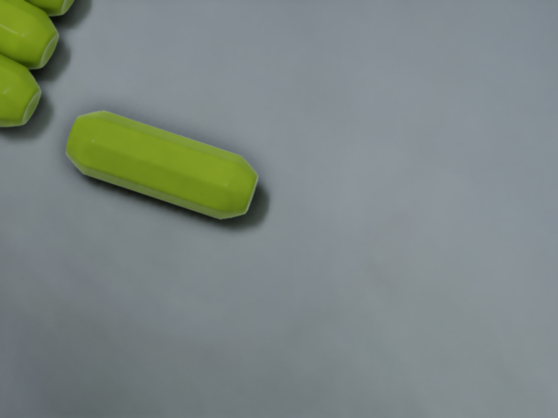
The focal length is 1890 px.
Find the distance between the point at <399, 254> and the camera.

approximately 521 mm

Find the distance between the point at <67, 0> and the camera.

approximately 532 mm

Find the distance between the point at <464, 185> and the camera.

approximately 530 mm

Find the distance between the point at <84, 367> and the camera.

approximately 503 mm

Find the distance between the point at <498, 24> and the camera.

approximately 548 mm

